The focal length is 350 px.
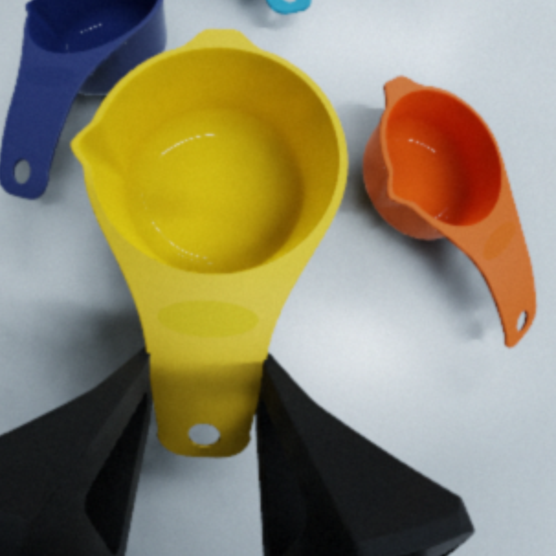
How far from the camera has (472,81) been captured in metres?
0.192

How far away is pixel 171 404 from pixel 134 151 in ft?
0.330

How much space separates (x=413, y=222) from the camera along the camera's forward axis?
0.477 ft

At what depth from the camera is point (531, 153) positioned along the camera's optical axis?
19.5cm

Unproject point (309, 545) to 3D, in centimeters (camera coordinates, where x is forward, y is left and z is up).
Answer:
(4.9, -0.8, -4.7)

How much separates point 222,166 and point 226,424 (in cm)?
10.8

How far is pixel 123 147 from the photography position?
0.388 ft

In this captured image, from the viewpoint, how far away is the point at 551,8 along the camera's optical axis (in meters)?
0.234

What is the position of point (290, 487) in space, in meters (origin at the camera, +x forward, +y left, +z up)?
(0.085, -0.006, -0.057)

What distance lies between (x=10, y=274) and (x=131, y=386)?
123mm

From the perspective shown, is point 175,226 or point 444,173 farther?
point 444,173

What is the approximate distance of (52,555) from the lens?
3.2cm

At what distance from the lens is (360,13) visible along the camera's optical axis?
0.604ft

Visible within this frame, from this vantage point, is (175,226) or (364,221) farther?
(364,221)

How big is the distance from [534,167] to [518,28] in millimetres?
152

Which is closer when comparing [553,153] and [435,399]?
[435,399]

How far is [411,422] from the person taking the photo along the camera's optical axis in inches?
6.53
